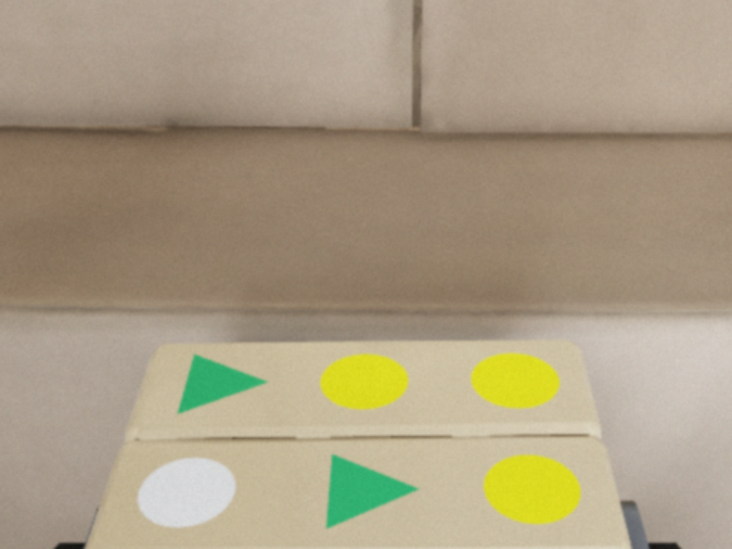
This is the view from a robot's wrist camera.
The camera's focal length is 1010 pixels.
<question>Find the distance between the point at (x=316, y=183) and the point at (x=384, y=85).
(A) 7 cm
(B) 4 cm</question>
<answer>B</answer>
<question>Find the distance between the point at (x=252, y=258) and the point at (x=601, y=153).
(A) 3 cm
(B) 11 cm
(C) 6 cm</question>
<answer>B</answer>
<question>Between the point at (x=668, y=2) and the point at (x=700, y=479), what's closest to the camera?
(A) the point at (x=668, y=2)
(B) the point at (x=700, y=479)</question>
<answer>B</answer>
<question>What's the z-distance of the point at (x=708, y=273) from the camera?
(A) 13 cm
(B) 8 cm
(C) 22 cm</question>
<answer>C</answer>
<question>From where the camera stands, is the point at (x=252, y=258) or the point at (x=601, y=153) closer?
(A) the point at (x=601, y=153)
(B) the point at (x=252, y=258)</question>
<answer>B</answer>
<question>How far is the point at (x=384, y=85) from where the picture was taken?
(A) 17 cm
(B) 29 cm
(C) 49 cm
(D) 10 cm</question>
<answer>B</answer>
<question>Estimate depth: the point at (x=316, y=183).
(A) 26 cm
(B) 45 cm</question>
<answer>A</answer>
